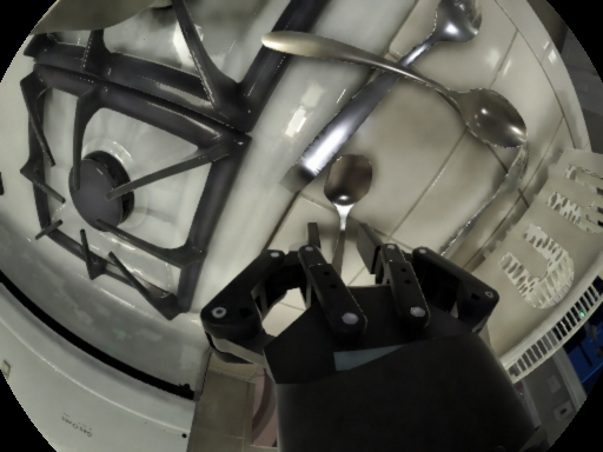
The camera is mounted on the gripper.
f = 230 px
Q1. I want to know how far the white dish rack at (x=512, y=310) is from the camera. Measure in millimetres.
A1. 128

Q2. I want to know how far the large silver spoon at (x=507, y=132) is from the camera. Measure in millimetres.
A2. 112

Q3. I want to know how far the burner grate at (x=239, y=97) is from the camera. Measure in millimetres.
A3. 120

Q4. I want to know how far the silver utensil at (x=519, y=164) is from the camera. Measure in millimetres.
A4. 124

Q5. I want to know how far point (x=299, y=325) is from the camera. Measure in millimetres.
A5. 79

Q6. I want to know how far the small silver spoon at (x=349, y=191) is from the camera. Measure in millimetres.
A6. 152

